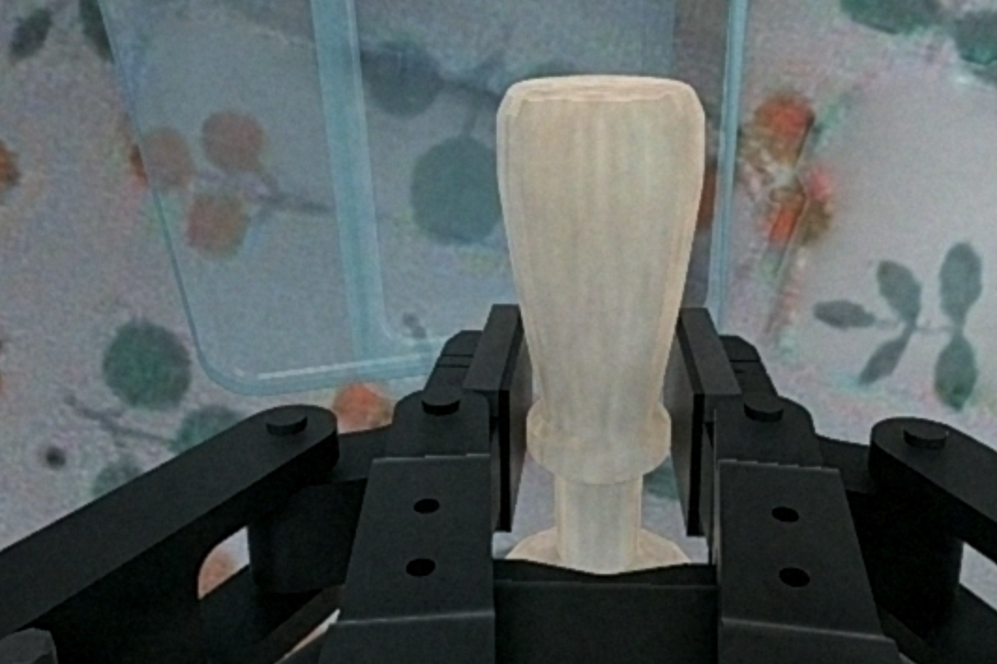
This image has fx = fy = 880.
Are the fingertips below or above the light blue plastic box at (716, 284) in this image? below
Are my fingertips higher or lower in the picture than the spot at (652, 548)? higher
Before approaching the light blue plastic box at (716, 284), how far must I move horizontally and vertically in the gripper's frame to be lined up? 4.0 cm to the right, then 3.0 cm down
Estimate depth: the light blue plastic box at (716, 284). 28.9 cm
